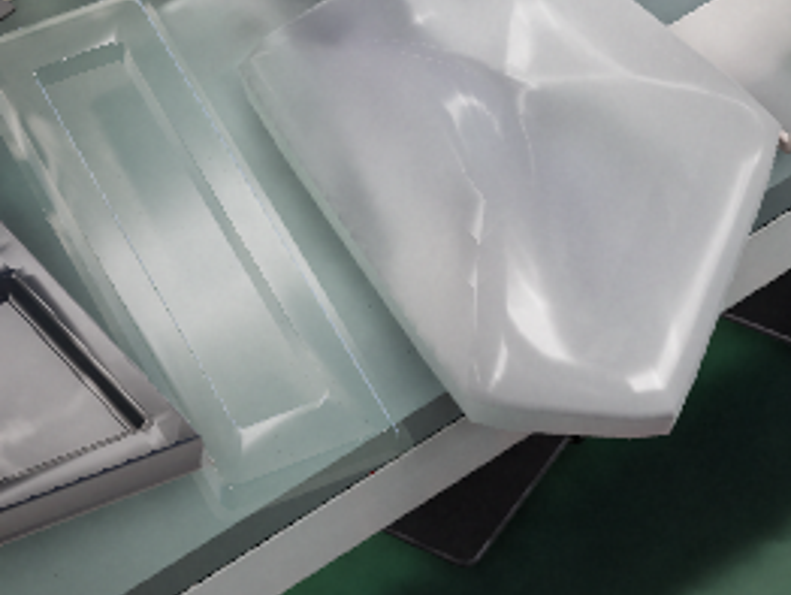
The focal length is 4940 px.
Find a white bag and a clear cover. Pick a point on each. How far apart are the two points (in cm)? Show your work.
White bag: pixel (611, 188), depth ≈ 184.6 cm
Clear cover: pixel (76, 143), depth ≈ 190.8 cm
Gap in the image plane ≈ 20.9 cm
Depth gap = 190.8 − 184.6 = 6.2 cm
Straight-line distance = √(gap in the image plane² + depth gap²) = √(20.9² + 6.2²) = 21.8 cm
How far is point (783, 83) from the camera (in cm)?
192.7
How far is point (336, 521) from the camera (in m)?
1.83
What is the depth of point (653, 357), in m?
1.81
